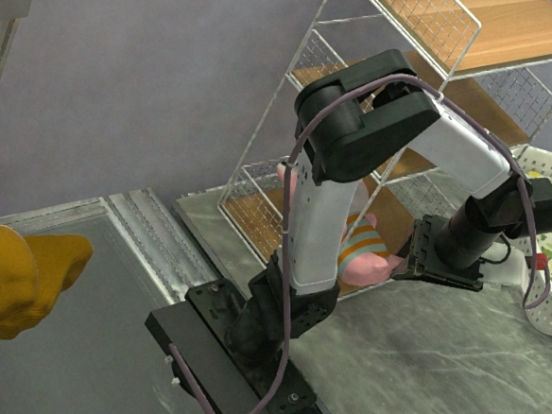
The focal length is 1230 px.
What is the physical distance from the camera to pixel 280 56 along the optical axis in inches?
62.88

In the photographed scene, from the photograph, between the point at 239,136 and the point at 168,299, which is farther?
the point at 239,136

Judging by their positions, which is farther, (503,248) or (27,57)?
(503,248)

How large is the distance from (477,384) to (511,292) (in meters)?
0.186

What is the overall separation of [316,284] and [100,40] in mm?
361

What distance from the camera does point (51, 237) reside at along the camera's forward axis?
135.6 centimetres

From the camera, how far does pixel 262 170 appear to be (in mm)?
1792

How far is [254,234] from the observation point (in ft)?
5.403

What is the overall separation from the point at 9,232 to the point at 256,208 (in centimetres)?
45.8

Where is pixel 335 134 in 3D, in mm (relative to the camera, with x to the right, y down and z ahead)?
(57, -70, 1190)

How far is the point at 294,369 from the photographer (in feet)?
4.861

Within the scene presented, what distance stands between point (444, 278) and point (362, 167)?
344mm

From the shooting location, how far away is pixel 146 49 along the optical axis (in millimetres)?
1425

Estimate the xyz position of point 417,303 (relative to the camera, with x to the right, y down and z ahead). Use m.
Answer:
(0.196, 0.135, 1.703)

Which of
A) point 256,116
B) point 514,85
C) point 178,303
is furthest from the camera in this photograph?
point 514,85

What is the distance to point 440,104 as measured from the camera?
1.246 meters

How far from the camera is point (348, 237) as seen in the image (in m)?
1.500
